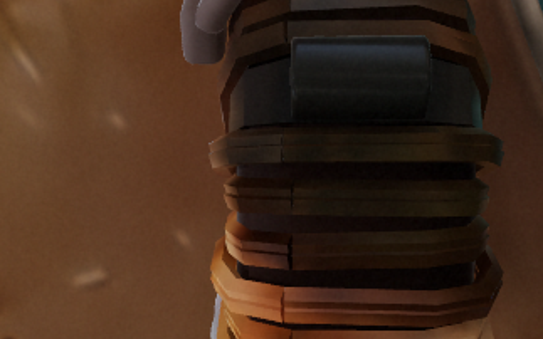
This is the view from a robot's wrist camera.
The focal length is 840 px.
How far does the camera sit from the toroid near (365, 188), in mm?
128mm
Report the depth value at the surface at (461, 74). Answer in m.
0.136m
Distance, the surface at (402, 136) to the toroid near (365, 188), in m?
0.010m
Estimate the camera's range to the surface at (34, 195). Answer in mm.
252mm
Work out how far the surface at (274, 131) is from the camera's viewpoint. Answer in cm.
12.9cm
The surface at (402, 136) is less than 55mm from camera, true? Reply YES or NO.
NO
